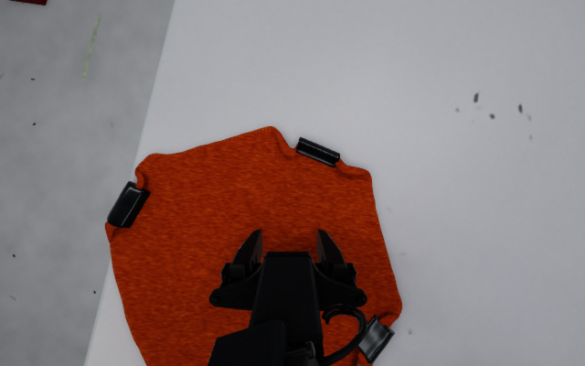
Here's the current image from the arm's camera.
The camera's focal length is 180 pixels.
Give me the range from the camera to point column 583, row 335. -> Roughly 198 mm.
please estimate depth for point column 80, row 28 -> 946 mm or so.
Let me know whether point column 398, row 177 is farther from the camera than 110 mm. -> yes
Estimate the distance from the camera to point column 539, row 98. -> 201 mm or so.
Guess how far point column 176, row 338 is from the lens. -> Roughly 196 mm from the viewpoint.
Tell me how far into the scene point column 473, row 10 sits, measured from the camera. -> 203 mm from the camera.
